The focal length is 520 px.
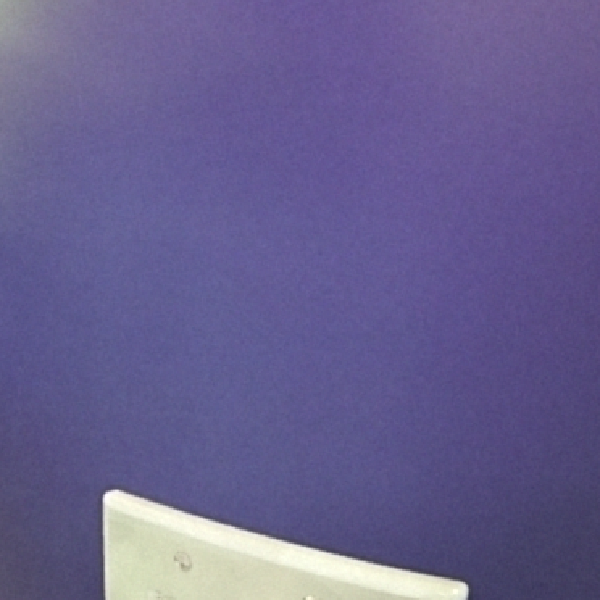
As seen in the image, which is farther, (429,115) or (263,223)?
(263,223)

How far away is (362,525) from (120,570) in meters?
0.09

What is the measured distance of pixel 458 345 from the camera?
11.9 cm

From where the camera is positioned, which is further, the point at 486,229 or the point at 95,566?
the point at 95,566

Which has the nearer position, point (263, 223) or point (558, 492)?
point (558, 492)

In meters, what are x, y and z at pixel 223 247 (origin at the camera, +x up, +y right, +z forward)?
(0.016, -0.023, 0.155)

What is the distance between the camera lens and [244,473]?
0.474 feet

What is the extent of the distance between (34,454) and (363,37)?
0.20 meters

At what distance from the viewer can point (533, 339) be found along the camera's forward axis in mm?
111

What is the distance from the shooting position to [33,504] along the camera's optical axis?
7.69 inches

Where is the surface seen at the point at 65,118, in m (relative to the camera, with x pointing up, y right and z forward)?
(0.082, -0.100, 0.203)

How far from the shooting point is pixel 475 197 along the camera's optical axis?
120 millimetres

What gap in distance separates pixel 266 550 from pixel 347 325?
66 mm

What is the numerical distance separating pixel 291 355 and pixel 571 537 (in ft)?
0.28

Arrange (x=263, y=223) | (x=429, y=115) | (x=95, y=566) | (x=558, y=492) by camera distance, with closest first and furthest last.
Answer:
(x=558, y=492) → (x=429, y=115) → (x=263, y=223) → (x=95, y=566)

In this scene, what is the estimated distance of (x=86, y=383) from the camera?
18.1 cm

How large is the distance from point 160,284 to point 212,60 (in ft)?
0.26

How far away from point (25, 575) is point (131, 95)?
0.721 ft

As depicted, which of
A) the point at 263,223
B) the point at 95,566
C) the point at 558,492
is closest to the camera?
the point at 558,492

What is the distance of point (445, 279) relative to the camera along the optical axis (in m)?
0.12

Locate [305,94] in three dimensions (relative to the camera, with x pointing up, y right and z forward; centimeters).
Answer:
(6.0, 0.3, 14.5)

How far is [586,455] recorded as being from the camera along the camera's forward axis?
0.10m

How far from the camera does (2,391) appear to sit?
0.21 meters
